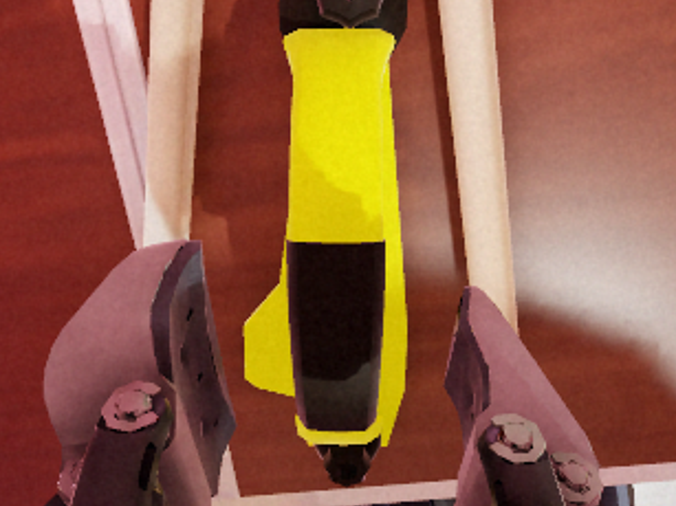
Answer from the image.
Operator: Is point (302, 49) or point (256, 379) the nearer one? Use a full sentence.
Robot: Checking point (302, 49) against point (256, 379), the one with less depth is point (302, 49).
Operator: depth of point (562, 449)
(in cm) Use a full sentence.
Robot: The depth of point (562, 449) is 8.5 cm.
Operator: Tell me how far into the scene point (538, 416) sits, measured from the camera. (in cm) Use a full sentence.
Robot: The photo places point (538, 416) at a depth of 9.0 cm.
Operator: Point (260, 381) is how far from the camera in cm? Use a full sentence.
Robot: In camera coordinates, point (260, 381) has a depth of 19.8 cm.
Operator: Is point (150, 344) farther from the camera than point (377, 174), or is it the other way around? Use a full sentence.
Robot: Depth comparison of point (150, 344) and point (377, 174): the farther is point (377, 174).
